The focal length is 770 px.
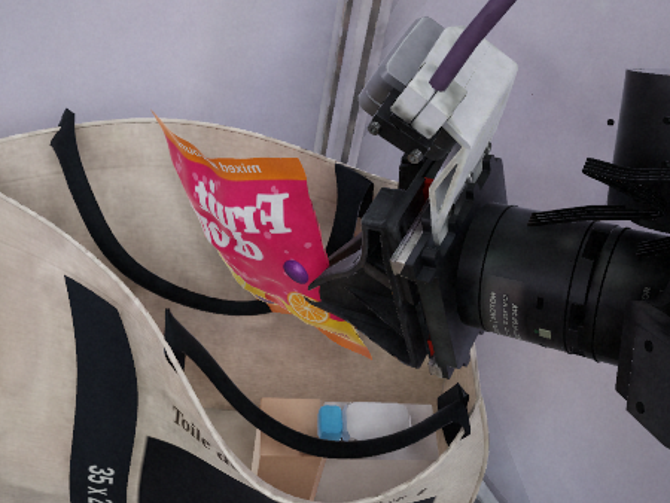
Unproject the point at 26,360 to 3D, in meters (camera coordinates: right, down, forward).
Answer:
(-0.194, 0.069, 0.490)

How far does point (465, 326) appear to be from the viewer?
0.351 meters

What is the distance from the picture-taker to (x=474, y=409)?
42.0cm

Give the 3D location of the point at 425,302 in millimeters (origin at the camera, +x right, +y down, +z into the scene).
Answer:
(38, 22, 329)

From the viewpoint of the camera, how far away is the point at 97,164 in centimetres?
48.8

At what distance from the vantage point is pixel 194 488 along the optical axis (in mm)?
531

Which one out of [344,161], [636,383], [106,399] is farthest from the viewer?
[344,161]

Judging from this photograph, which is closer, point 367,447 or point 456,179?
point 456,179

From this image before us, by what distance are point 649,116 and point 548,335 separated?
0.096 meters

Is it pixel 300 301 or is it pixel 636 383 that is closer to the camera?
pixel 636 383

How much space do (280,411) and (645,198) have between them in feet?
1.026

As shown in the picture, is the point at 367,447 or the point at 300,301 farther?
the point at 367,447

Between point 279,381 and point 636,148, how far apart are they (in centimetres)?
39.7

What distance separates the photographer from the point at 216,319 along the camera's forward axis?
1.874 ft

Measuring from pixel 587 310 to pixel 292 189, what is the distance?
149 millimetres

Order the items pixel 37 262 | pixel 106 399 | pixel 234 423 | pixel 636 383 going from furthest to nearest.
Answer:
pixel 234 423, pixel 106 399, pixel 37 262, pixel 636 383

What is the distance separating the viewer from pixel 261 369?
609 millimetres

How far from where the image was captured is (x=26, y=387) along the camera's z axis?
498 mm

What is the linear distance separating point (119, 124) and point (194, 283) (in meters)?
0.129

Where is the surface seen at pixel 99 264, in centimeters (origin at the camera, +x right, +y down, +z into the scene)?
(-13.3, 0.7, 43.9)

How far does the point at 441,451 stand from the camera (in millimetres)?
632

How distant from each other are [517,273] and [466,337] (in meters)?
0.053

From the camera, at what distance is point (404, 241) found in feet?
1.027
